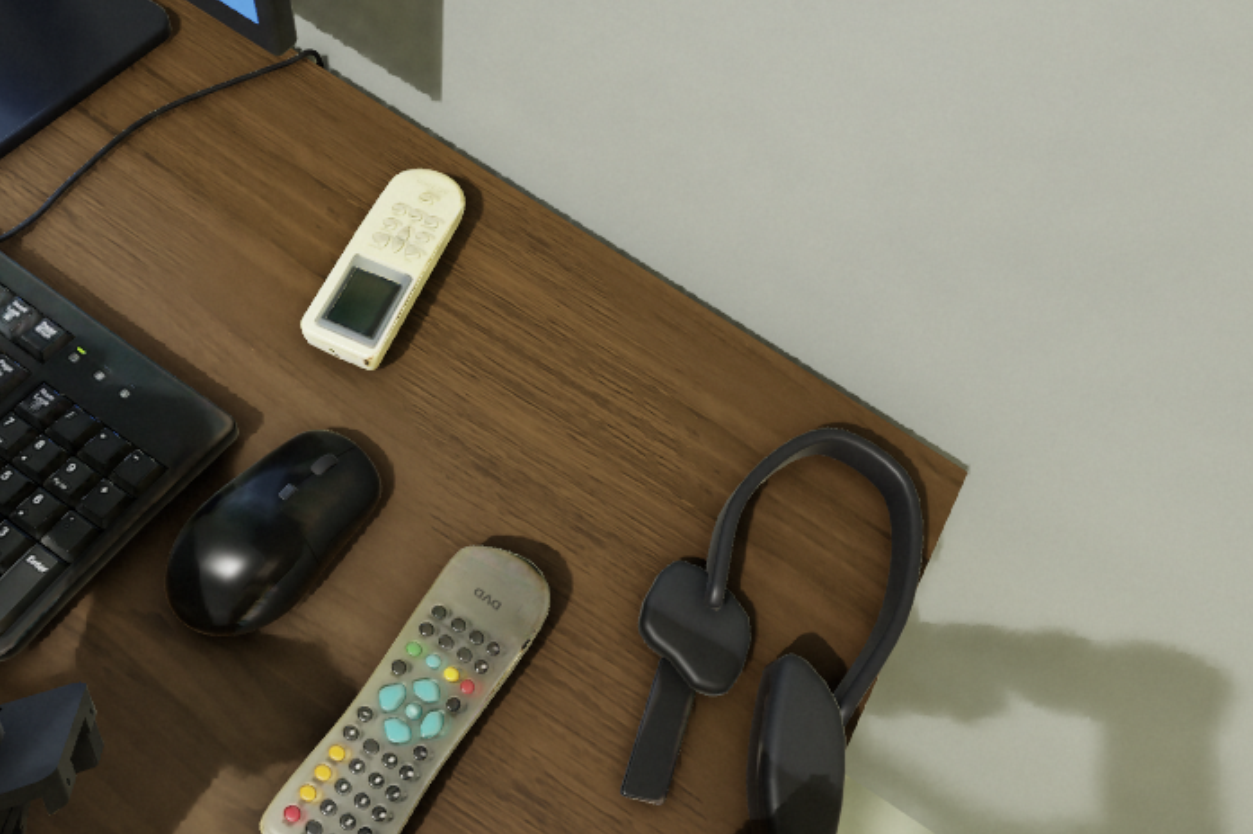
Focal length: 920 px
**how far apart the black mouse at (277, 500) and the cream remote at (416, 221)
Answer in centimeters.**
18.1 cm.

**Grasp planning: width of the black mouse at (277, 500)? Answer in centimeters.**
6.1 cm.

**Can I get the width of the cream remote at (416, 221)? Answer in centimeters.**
4.7 cm.

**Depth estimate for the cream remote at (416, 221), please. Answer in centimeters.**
52.2 cm.

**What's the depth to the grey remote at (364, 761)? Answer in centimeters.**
39.7 cm.

